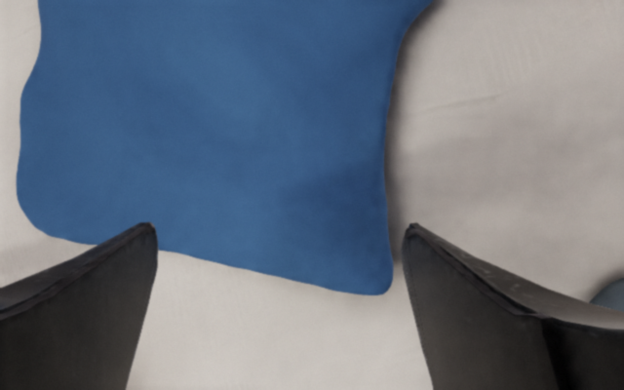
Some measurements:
How far off is pixel (198, 263) from whoever took this picture?
a: 29 cm b: 14 cm c: 21 cm
a

Check whether the distance from the camera to pixel (208, 224) is below 20 cm.
a: Yes b: No
b

Would you say pixel (537, 362) or pixel (147, 143) is farther from the camera?
a: pixel (537, 362) b: pixel (147, 143)
b

which is nearer, pixel (372, 9) or pixel (8, 387)
a: pixel (8, 387) b: pixel (372, 9)
a

Distance of pixel (604, 70) from the lens?
a: 50 cm b: 107 cm c: 23 cm d: 11 cm
c

What's the distance between pixel (8, 387) and pixel (372, 9)?
a: 22 cm b: 39 cm
a

